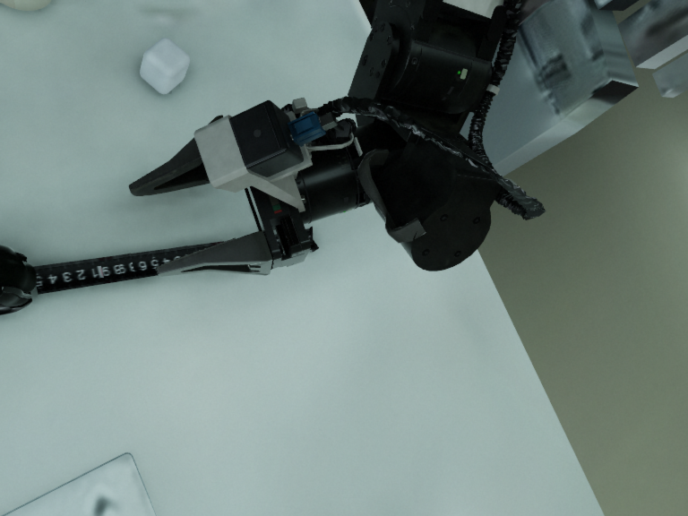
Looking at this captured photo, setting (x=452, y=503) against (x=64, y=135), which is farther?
(x=452, y=503)

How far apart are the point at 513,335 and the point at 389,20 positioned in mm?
425

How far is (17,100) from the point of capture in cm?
42.5

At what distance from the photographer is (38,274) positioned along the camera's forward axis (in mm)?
388

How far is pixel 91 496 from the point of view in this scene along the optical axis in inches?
14.60

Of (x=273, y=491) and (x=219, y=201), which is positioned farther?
(x=219, y=201)

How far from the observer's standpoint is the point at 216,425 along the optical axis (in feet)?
1.404

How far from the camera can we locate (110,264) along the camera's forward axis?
41.5cm

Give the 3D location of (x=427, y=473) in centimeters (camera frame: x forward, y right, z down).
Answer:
(51.2, 8.4, 21.6)

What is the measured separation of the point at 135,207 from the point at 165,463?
21.5 centimetres

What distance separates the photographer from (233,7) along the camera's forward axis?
55.9cm

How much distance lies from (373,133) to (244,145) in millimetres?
128

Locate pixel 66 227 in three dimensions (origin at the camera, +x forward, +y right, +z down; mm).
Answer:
(415, -226, -24)

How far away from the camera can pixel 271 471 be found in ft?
1.441

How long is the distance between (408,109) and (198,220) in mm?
224

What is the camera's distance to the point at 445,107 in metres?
0.352

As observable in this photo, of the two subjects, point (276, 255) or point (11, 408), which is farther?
point (11, 408)
